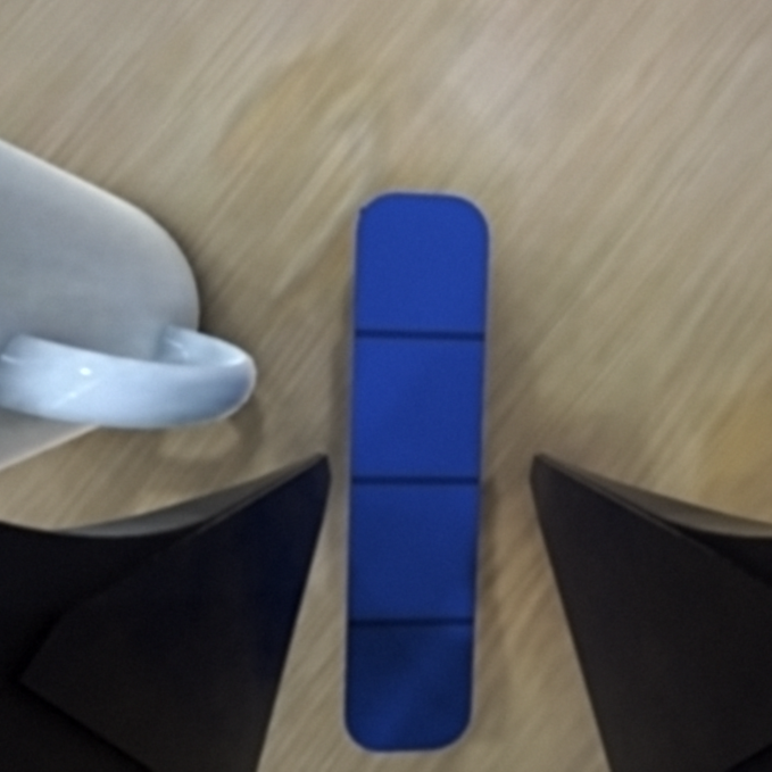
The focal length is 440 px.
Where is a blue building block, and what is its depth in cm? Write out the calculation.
Position in the image: (404, 550)
Opposite edges: (403, 751), (424, 193)
Span in the image = √((424 − 403)² + (751 − 193)²) = 558 px
True span ≈ 12.3 cm
Depth = focal length × true span ÷ span in the image = 440 × 12.3 ÷ 558 = 9.7 cm
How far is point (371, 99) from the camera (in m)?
0.15
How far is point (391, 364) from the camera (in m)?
0.10
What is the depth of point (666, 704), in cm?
6.1
